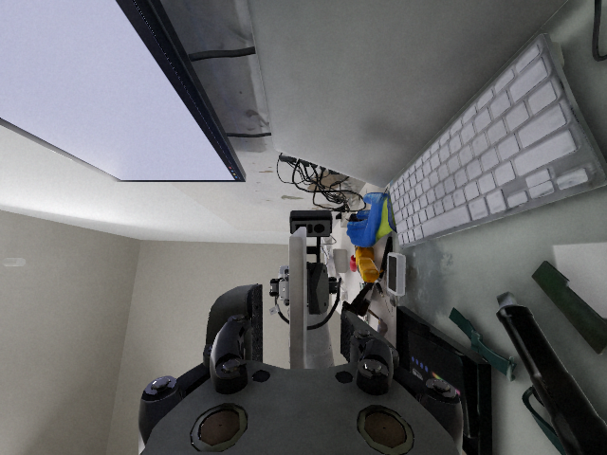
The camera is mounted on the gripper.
- farther target (the black flashlight near <578, 415>, the blue glove near <378, 210>): the blue glove
- point <9, 305> depth value: 1.261 metres
- more distant of point <189, 228> / the small green strip near <554, 288>: point <189, 228>
- depth of the white keyboard near <474, 157>: 0.229 metres
- point <300, 327> camera depth: 0.138 metres
